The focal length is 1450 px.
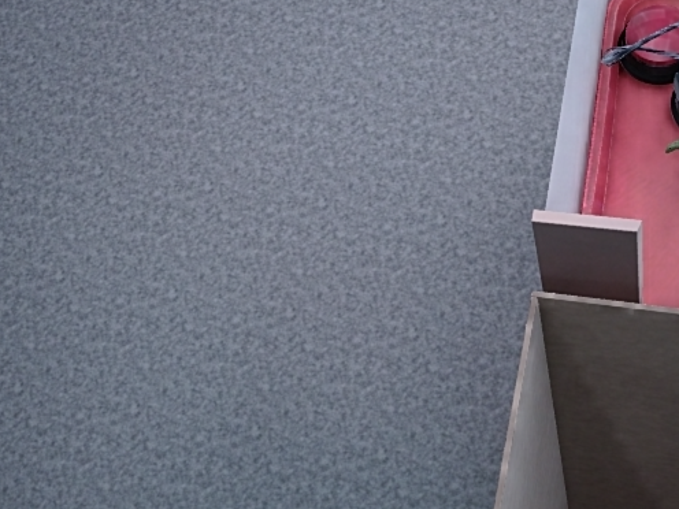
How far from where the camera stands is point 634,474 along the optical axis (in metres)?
1.573

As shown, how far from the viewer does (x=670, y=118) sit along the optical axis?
1484mm

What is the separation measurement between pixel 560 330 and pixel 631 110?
1.113 feet

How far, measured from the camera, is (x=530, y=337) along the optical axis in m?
1.194

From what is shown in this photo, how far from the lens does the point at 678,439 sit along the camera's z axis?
4.744 feet

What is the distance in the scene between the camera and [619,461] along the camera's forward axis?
5.072 feet

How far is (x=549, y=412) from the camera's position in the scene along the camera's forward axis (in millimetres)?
1407

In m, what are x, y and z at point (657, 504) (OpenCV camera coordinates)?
(0.367, 0.288, 1.652)

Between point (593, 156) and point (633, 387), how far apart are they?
0.254m

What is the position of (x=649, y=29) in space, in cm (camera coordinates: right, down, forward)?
(32.2, -23.4, 148.8)

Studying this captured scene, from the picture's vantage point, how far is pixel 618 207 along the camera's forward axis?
1.449 meters

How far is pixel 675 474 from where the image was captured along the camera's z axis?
154.3cm

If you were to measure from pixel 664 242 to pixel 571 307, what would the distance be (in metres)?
0.252

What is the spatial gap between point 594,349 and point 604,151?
27.1cm

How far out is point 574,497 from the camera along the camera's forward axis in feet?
5.568

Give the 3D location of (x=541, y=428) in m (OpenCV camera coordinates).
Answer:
(0.190, 0.164, 1.352)
